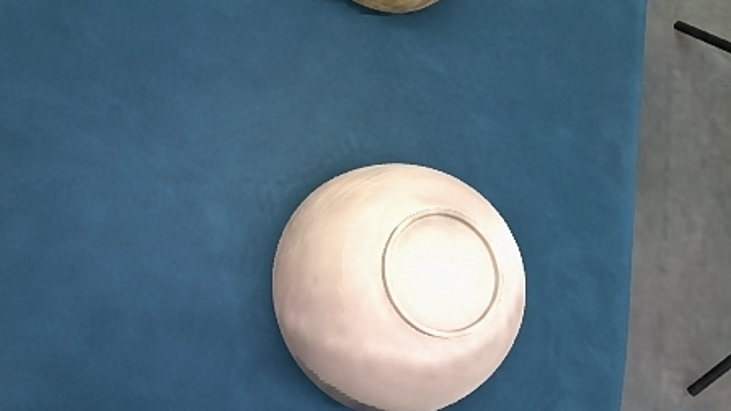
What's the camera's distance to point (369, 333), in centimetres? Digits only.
36.6
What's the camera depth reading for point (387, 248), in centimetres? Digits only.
36.7
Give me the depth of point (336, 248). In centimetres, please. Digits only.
37.3
